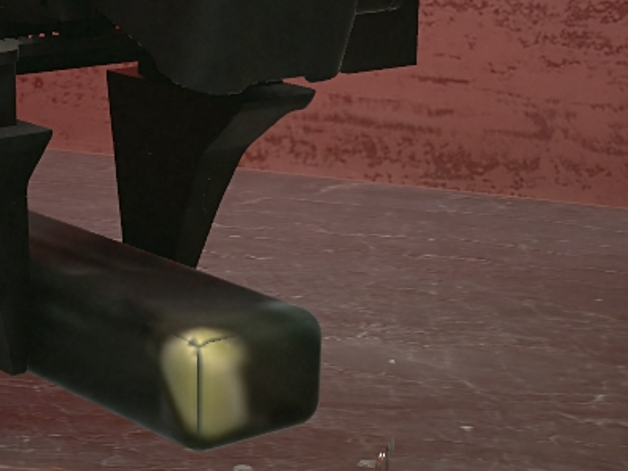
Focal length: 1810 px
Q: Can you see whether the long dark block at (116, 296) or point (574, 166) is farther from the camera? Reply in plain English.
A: It would be point (574, 166).
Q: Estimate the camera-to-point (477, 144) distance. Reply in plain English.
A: About 113.4cm.
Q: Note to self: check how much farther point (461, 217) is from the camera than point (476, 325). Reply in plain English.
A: About 20.5cm.
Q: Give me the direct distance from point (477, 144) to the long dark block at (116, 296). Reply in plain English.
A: Roughly 71.6cm.
